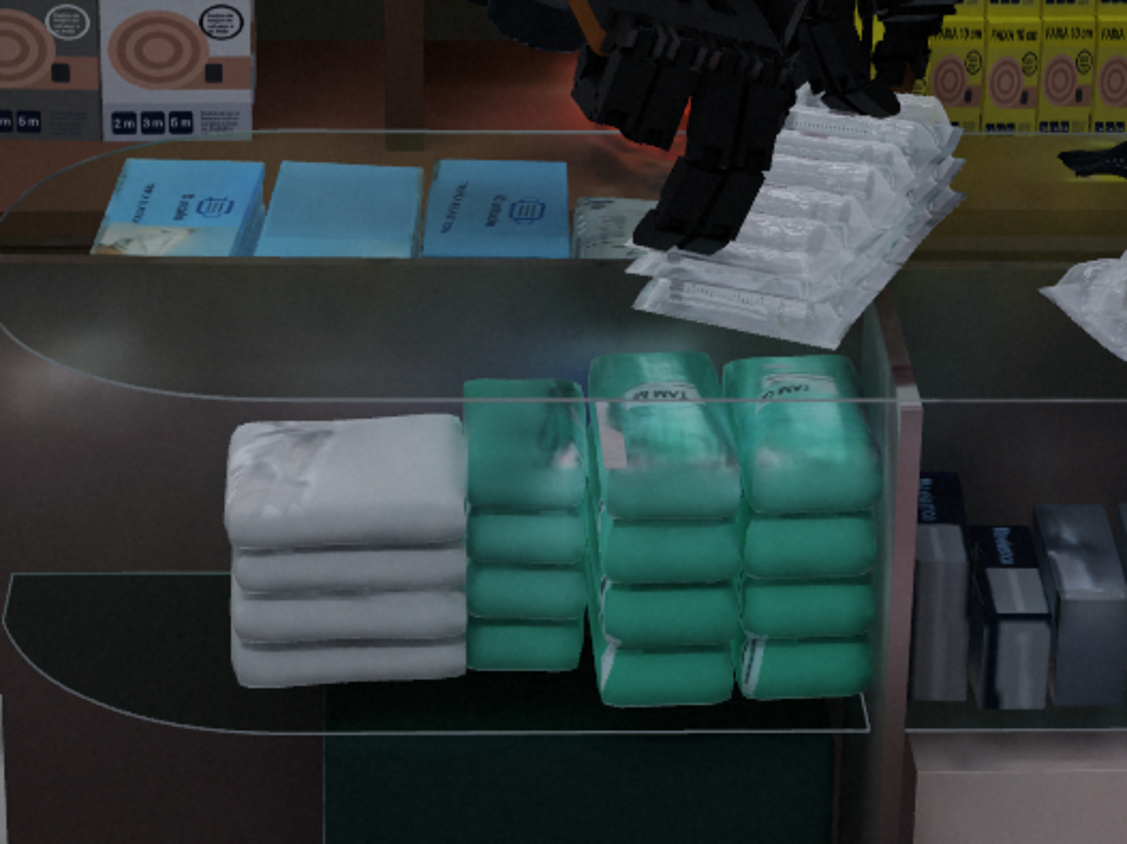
**Question:** Grasp planning: width of the pale wrapped packs @ (x=330, y=543) (centimetres)?
**Answer:** 15

